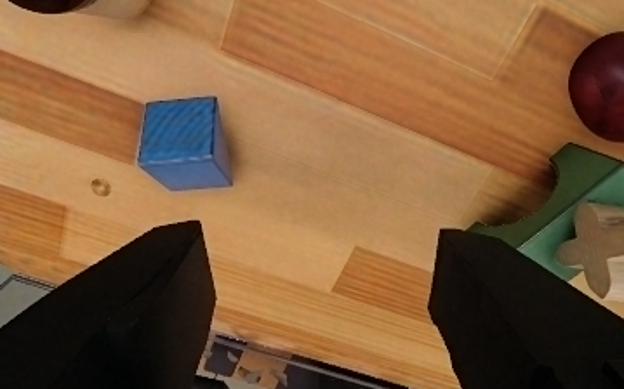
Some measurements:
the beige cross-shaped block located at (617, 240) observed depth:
10.6 cm
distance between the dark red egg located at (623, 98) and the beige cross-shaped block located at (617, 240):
5.5 cm
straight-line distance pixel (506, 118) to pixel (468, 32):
3.9 cm
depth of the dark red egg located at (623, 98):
12.2 cm
